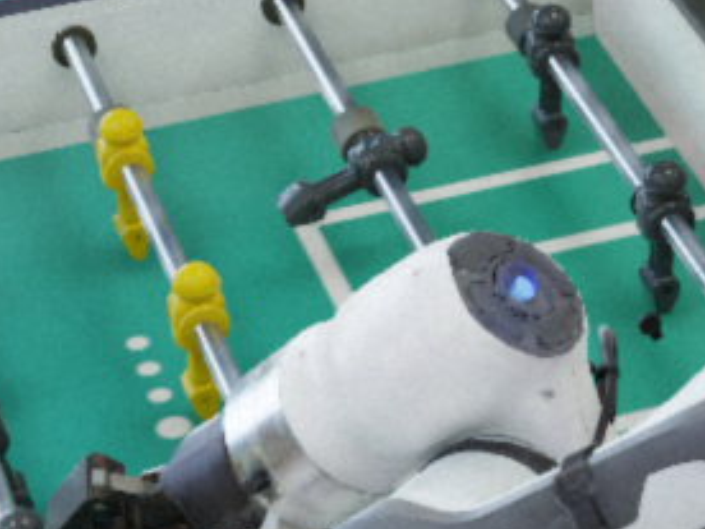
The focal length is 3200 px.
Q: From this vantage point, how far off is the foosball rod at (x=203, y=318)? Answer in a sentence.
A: It's 190 centimetres away.
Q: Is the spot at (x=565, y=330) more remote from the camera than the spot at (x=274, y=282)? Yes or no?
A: No.
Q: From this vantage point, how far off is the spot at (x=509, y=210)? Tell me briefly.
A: 213 centimetres from the camera.
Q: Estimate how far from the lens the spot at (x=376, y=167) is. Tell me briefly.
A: About 202 centimetres from the camera.
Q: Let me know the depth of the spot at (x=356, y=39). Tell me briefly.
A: Around 225 centimetres.
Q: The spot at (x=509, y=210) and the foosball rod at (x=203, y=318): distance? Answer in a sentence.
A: It's about 31 centimetres.
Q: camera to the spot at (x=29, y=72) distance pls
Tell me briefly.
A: About 219 centimetres from the camera.
